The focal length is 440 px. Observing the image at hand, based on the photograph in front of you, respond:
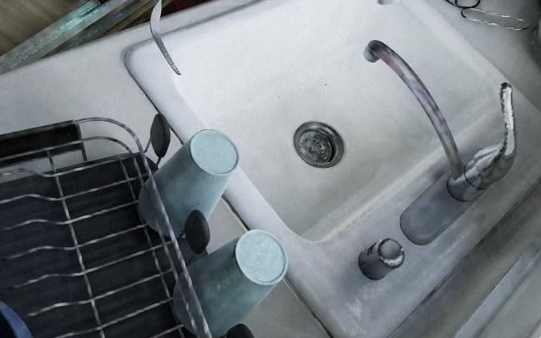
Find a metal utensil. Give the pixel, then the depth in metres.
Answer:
(154, 29), 0.401 metres

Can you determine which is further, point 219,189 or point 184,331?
point 184,331

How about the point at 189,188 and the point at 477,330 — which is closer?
the point at 189,188

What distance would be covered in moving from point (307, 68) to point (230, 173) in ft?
2.022

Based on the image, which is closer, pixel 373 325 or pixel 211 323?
pixel 211 323

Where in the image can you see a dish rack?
(21,150)

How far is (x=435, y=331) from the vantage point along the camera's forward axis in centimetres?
55.8

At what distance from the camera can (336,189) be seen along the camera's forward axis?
886 millimetres

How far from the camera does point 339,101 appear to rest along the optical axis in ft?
3.269

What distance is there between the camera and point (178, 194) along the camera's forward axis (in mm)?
465

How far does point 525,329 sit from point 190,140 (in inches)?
13.98

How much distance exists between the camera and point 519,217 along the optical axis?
0.722 m

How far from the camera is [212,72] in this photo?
79.0 centimetres

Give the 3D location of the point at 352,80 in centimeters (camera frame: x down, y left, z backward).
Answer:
(-20.9, -19.4, -103.4)

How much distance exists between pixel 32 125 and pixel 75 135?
132mm

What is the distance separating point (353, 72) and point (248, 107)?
0.949 feet

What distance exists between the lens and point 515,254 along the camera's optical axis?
0.596m

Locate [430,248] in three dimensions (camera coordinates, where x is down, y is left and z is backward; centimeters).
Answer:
(11.7, -23.7, -64.6)

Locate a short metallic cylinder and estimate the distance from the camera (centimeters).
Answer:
(368,263), 58.4 centimeters

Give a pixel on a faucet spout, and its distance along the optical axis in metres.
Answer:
[370, 52], 0.600 metres

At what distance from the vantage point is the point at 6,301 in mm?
474
